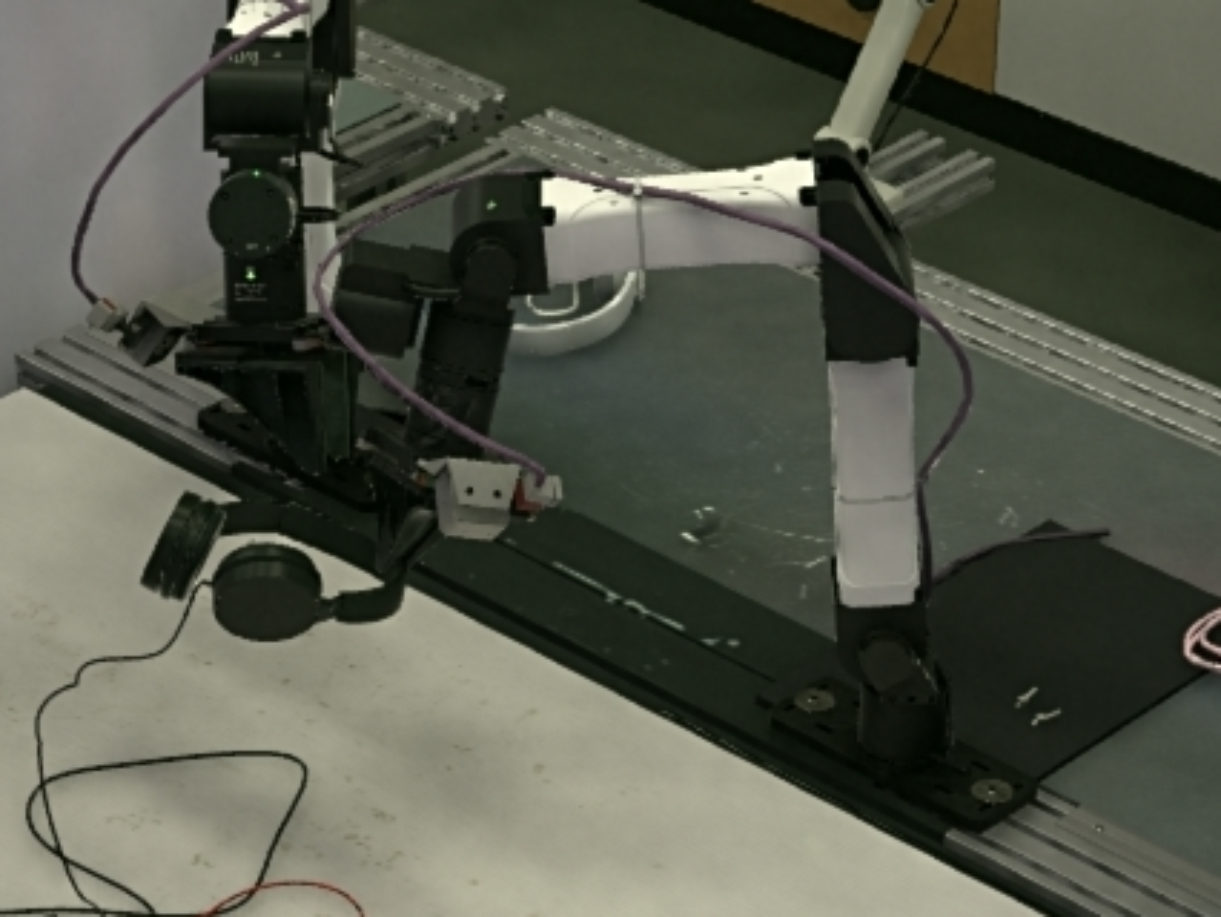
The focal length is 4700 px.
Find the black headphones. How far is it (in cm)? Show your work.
Pixel: (285, 608)
Opposite edges: (164, 524), (380, 620)
Apparent span = √((380 − 164)² + (620 − 524)²) = 236 px
Physical span ≈ 15.8 cm
Distance = focal length × physical span ÷ apparent span = 4700 × 15.8 ÷ 236 = 314.7 cm
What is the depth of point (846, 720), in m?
3.35
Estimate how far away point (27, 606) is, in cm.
351.0
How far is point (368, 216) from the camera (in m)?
4.05
